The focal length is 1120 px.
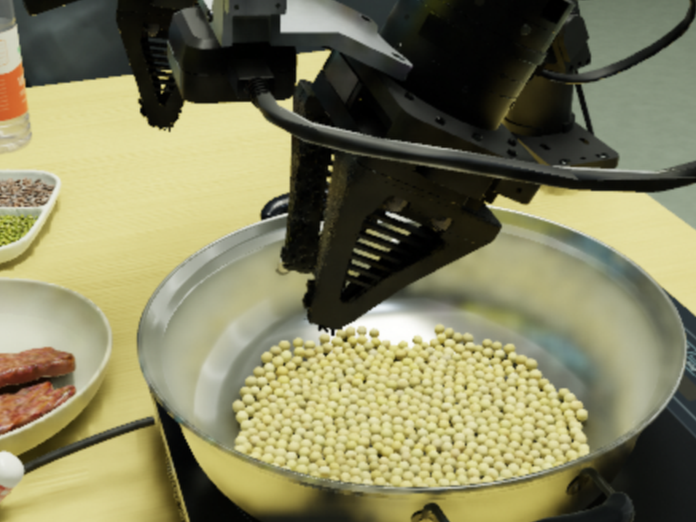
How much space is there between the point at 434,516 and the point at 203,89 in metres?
0.21

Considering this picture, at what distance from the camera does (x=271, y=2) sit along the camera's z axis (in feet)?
1.19

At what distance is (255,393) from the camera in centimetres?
63.9

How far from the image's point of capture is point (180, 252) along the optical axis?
3.033 ft

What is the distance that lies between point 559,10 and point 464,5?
0.04 m

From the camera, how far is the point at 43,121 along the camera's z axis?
119.1 cm

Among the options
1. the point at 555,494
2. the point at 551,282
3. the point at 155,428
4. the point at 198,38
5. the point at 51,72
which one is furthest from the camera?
the point at 51,72

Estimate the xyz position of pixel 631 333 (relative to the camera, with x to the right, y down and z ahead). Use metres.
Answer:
(0.153, 0.039, 0.609)

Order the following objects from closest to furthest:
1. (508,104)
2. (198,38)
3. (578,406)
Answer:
(198,38)
(508,104)
(578,406)

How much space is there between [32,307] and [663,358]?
18.48 inches

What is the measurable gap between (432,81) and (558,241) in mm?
285

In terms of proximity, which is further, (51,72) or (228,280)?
(51,72)

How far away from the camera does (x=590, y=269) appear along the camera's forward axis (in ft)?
2.11

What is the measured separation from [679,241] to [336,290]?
567mm

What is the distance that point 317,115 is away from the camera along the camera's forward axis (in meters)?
0.45

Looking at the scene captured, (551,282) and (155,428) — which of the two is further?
(155,428)

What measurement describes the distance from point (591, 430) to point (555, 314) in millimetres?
86

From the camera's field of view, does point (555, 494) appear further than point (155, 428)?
No

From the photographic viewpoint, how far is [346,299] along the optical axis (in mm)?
438

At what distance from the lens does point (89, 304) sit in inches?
31.08

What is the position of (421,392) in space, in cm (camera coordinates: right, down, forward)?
(4.2, 7.5, 64.2)

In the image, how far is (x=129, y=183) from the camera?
1046 mm

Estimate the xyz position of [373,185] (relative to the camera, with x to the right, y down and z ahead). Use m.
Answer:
(0.009, -0.026, 0.391)
